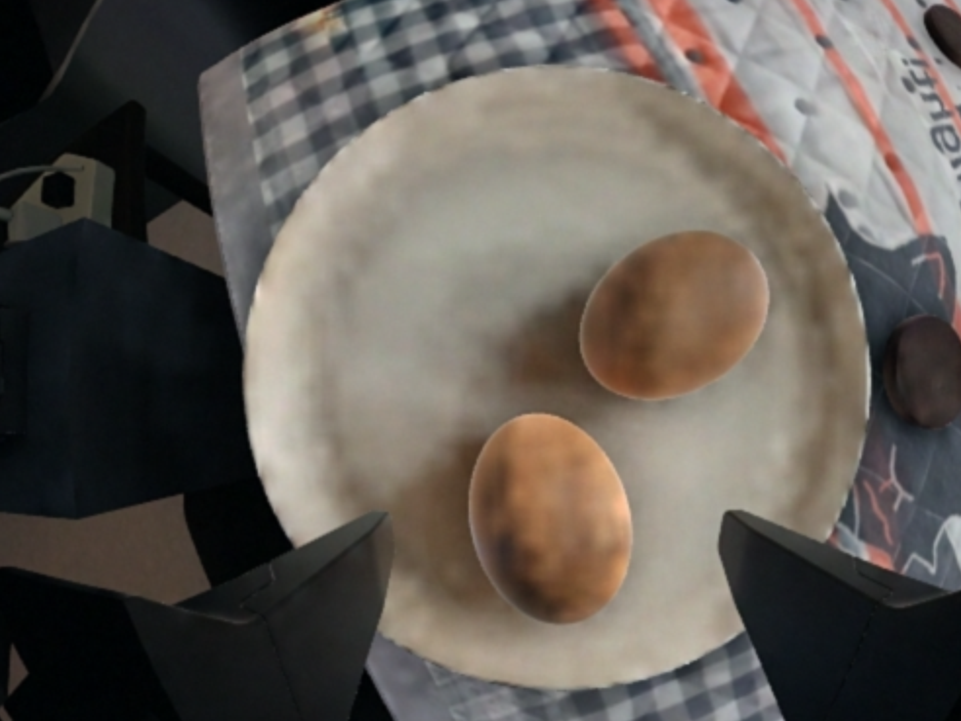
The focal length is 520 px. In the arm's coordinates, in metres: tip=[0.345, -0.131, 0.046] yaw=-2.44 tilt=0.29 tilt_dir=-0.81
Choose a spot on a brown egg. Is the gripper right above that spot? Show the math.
Brown egg: pixel (710, 290)
Going straight down, the gripper lands at: (557, 526)
Offset right in the picture ≈ 0.037 m
Offset up in the picture ≈ 0.058 m
Picture right, in the arm's axes = (cos(yaw), sin(yaw)) = (cos(-2.44), sin(-2.44)) = (-0.764, -0.645)
Picture up, in the arm's axes = (-sin(yaw), cos(yaw)) = (0.645, -0.764)
Move = offset right × picture right + offset up × picture up = 0.037 × (-0.764, -0.645) + 0.058 × (0.645, -0.764) = (0.009, -0.068) m
Goal = tip + move = (0.345, -0.131) + (0.009, -0.068) = (0.354, -0.199) m
Distance to move = √(0.009² + (-0.068)²) = 0.069 m
Lined up (within 0.02 m)? 0.069 ≥ 0.02, so no
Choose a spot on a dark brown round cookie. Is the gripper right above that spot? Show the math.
Dark brown round cookie: pixel (919, 380)
Going straight down, the gripper lands at: (557, 526)
Offset right in the picture ≈ 0.139 m
Offset up in the picture ≈ 0.044 m
Picture right, in the arm's axes = (cos(yaw), sin(yaw)) = (cos(-2.44), sin(-2.44)) = (-0.764, -0.645)
Picture up, in the arm's axes = (-sin(yaw), cos(yaw)) = (0.645, -0.764)
Move = offset right × picture right + offset up × picture up = 0.139 × (-0.764, -0.645) + 0.044 × (0.645, -0.764) = (-0.078, -0.123) m
Goal = tip + move = (0.345, -0.131) + (-0.078, -0.123) = (0.267, -0.254) m
Distance to move = √((-0.078)² + (-0.123)²) = 0.146 m
Lined up (within 0.02 m)? 0.146 ≥ 0.02, so no
